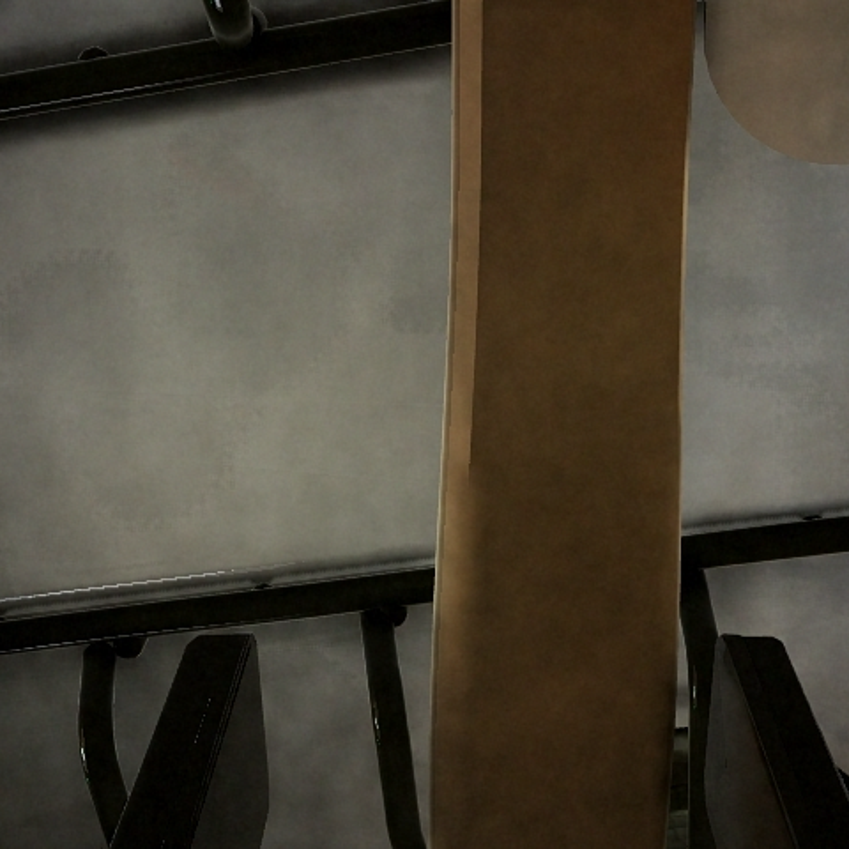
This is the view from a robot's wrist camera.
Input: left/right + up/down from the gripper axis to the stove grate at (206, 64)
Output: Left by 1.8 in; up by 1.9 in
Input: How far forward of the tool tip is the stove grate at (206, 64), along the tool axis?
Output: Approximately 4.1 in
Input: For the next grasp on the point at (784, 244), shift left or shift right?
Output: Right
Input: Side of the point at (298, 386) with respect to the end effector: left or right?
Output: Left
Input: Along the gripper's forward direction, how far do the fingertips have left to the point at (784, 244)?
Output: Approximately 4.1 in
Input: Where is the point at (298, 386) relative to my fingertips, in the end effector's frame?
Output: Left by 1.3 in; down by 0.4 in; forward by 4.2 in
